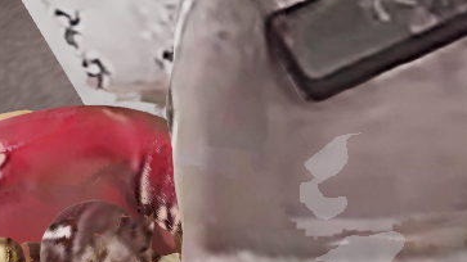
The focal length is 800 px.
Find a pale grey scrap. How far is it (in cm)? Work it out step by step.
Pixel: (381, 253)
Opposite edges: (324, 261), (400, 251)
Apparent size = sqrt((400 - 324)^2 + (261 - 251)^2) = 77 px
True size: about 3.3 cm
Distance = focal length * true size / apparent size = 800 * 3.3 / 77 = 34.3 cm
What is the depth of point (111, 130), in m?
0.55
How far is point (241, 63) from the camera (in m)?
0.43
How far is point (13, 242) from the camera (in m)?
0.55
